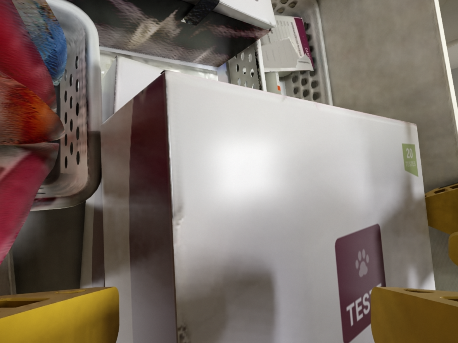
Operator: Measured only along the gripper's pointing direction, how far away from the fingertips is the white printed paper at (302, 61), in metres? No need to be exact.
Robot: 0.27 metres
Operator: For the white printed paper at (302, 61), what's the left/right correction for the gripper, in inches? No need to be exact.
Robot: 3 inches to the right
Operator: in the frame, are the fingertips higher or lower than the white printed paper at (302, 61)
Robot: Lower
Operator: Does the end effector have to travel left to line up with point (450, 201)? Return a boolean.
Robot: False
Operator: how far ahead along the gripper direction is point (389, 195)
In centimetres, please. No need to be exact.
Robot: 9 centimetres
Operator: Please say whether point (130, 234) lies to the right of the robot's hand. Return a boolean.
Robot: False
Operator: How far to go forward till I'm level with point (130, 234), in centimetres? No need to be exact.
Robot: 3 centimetres
